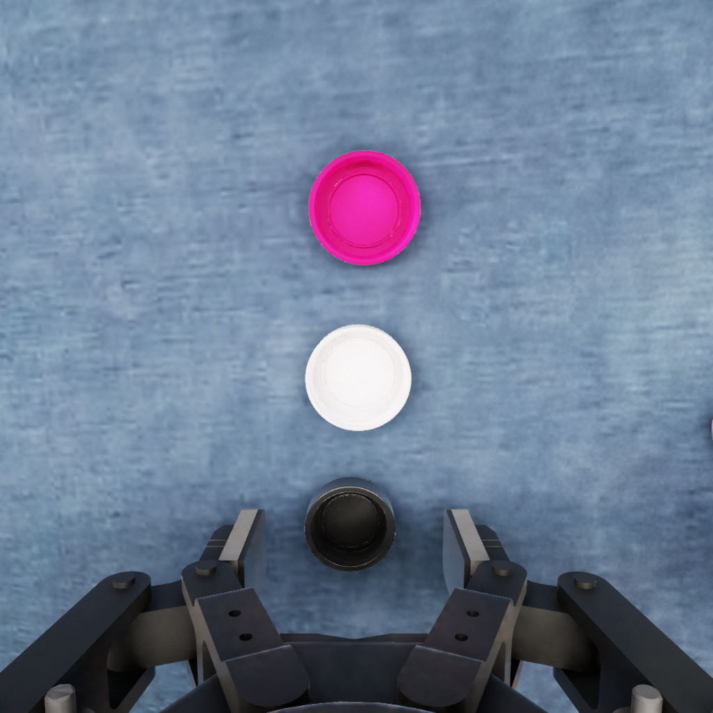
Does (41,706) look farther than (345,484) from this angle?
No

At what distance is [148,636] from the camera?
155 mm

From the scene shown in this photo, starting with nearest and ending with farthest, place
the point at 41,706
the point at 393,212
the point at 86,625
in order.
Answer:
the point at 41,706
the point at 86,625
the point at 393,212

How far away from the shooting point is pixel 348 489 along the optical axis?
0.212 metres

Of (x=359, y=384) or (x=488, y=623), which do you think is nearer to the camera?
(x=488, y=623)

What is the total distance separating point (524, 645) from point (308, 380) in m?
0.094

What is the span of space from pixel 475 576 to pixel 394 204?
4.38 inches

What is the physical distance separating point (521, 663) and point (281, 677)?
7.7 centimetres

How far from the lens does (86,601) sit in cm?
14.9

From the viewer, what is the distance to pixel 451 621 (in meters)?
0.132

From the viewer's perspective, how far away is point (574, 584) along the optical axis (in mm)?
157

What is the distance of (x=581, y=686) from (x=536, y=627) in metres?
0.015

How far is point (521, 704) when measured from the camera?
0.117 m

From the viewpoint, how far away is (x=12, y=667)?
12.6 centimetres

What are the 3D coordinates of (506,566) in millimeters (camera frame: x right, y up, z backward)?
(36, -51, -162)

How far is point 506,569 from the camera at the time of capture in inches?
6.32

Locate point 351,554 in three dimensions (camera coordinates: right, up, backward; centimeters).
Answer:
(-0.2, -6.6, -22.4)
